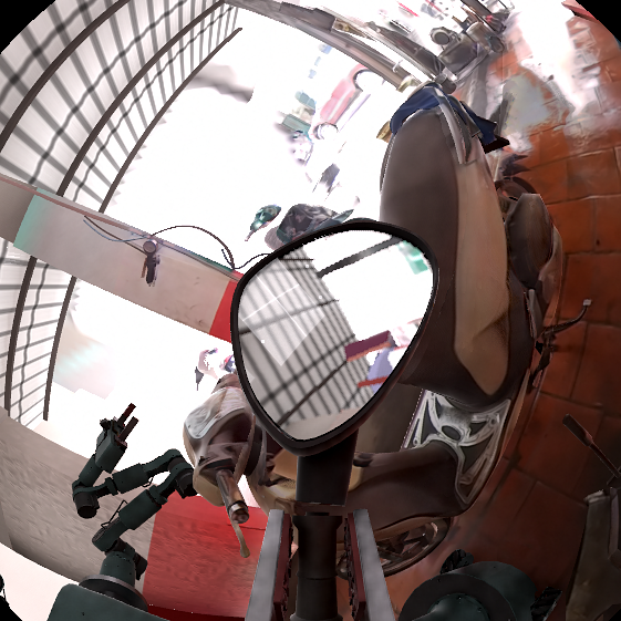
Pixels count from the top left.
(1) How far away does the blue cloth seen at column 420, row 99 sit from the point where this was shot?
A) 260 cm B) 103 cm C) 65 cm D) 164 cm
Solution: C
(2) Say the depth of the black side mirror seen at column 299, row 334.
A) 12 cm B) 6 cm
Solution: A
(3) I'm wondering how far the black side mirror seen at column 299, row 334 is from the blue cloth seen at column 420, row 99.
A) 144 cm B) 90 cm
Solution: B
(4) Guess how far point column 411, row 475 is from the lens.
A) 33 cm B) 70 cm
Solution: B
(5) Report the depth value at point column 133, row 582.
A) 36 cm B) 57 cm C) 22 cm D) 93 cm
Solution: A
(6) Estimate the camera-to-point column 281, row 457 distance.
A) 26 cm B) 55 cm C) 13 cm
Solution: B
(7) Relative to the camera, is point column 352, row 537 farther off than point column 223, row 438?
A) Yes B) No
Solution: B
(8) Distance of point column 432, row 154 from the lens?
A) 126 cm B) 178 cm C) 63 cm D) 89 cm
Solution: C
